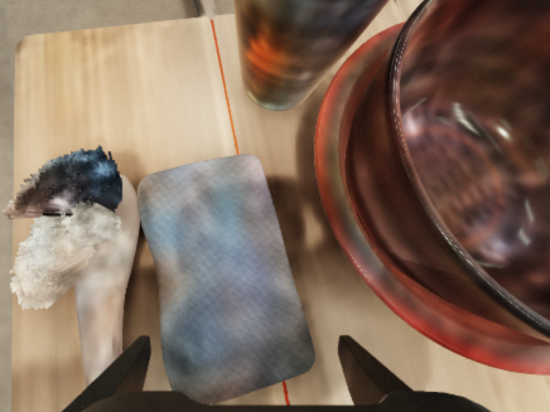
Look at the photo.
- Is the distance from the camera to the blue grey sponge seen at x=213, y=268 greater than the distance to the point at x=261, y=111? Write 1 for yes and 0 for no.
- 0
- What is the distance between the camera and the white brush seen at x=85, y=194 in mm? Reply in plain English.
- I'd say 121 millimeters.
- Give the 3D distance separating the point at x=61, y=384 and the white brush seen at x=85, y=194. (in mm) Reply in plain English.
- Roughly 103 millimeters.
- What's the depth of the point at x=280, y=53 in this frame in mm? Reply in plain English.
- Close to 127 millimeters.
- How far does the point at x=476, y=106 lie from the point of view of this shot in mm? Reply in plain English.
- Around 176 millimeters.
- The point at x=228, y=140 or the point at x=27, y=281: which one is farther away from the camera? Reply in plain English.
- The point at x=228, y=140 is further away.
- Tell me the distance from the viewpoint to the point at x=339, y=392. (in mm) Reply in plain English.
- 167 millimeters or so.
